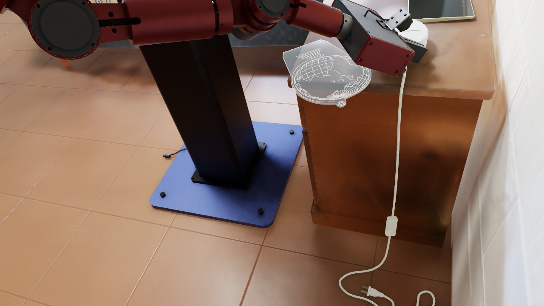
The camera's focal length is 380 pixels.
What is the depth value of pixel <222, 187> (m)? From where the picture was taken, pixel <222, 187> is about 1.202 metres away.
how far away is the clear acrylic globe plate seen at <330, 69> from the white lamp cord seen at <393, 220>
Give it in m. The white lamp cord seen at <393, 220> and the clear acrylic globe plate seen at <330, 69> are 0.365 metres apart.
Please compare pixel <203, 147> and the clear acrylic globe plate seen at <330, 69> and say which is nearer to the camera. Out of pixel <203, 147> and the clear acrylic globe plate seen at <330, 69>, closest to the camera is the clear acrylic globe plate seen at <330, 69>.
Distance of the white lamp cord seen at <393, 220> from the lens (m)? The white lamp cord seen at <393, 220> is at a depth of 0.831 metres.
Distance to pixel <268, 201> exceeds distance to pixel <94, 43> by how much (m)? How much farther pixel <268, 201> is than pixel <94, 43> from the camera: 0.651 metres.
